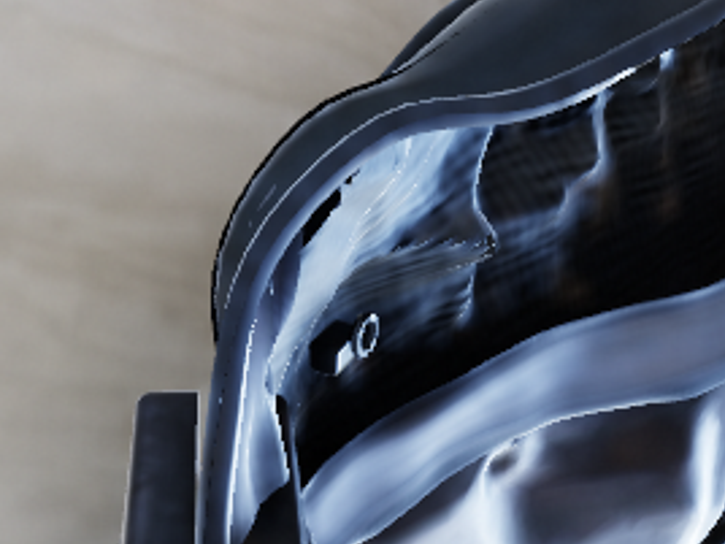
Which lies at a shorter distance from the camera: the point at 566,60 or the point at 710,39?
point at 566,60
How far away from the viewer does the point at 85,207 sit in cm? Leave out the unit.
14.0
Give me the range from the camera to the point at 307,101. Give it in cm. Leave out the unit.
17.7
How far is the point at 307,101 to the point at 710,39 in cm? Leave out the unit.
8.4
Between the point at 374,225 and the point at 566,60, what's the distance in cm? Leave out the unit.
3.4
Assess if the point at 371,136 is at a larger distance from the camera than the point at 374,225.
No.
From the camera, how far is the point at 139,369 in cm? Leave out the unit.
14.4
